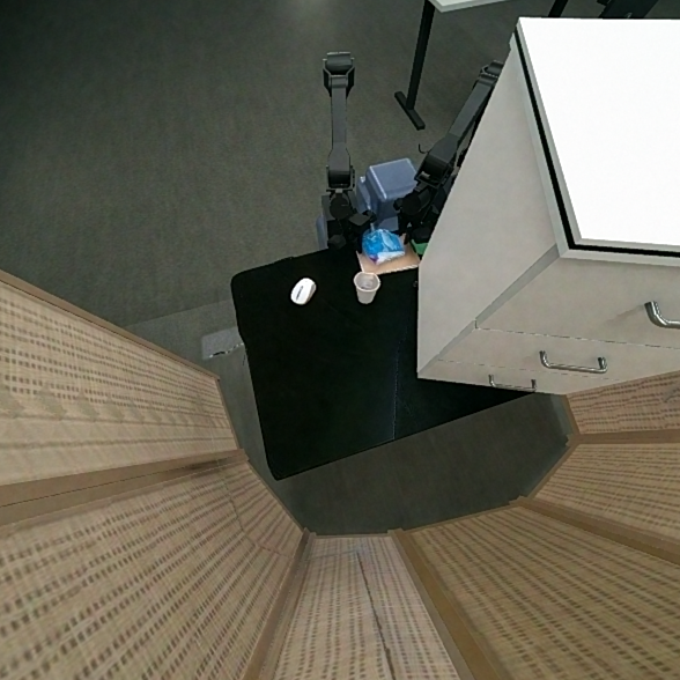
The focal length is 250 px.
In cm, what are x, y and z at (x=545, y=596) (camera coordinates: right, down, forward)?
(50.9, 64.0, 60.5)

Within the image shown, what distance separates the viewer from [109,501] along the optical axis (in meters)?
0.506

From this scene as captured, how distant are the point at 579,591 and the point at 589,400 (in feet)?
3.162

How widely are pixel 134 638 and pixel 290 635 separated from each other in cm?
37.1

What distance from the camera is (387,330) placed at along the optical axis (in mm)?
798

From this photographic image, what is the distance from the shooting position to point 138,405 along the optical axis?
741mm

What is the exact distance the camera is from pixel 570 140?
10.22 inches

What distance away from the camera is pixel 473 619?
22.86 inches

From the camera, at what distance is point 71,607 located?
0.335 metres

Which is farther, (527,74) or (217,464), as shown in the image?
(217,464)

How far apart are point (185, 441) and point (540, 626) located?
1.090 metres

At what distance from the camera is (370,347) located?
2.545 feet

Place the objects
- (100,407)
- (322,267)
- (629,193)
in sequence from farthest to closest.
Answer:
1. (322,267)
2. (100,407)
3. (629,193)

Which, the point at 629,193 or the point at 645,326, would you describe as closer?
the point at 629,193

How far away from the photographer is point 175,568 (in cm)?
50.3

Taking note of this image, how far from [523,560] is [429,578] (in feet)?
0.973

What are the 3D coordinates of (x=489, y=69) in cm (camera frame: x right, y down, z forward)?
(37.9, -68.3, 65.6)
